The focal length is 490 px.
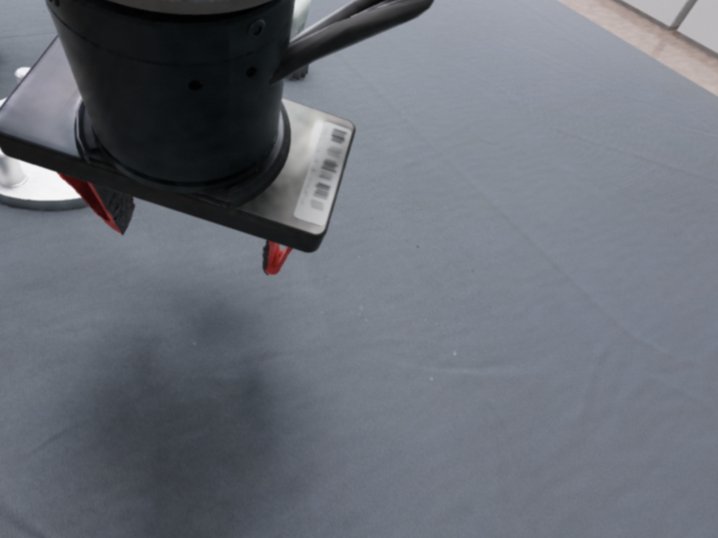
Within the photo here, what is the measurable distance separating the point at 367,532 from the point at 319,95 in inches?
14.81

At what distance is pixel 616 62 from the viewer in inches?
25.72

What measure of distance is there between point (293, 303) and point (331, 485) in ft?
0.36

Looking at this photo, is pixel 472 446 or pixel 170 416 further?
pixel 472 446

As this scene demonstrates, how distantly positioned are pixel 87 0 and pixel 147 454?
0.21 m

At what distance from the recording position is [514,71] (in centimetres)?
58.1

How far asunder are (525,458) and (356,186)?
22.7 centimetres

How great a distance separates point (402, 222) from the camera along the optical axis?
37.8cm

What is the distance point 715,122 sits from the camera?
1.950ft

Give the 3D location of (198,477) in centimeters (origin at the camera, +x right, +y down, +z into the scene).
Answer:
(-7.8, 10.1, 23.7)

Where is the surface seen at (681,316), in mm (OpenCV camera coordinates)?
(237, 35, 374)

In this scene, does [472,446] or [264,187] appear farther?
[472,446]

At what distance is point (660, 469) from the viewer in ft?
0.96

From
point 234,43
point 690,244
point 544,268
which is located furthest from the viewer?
point 690,244

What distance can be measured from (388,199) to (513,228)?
0.10 meters

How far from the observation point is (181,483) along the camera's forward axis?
233 mm

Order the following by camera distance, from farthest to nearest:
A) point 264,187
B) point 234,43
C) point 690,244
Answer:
point 690,244 → point 264,187 → point 234,43

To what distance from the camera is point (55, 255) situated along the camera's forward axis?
0.30 meters

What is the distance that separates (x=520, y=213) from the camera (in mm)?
413

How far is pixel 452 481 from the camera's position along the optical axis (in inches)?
10.31

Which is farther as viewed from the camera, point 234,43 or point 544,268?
point 544,268

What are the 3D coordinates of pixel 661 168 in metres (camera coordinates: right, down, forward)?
(0.303, -0.102, 0.503)

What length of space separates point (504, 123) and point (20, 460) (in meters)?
0.48
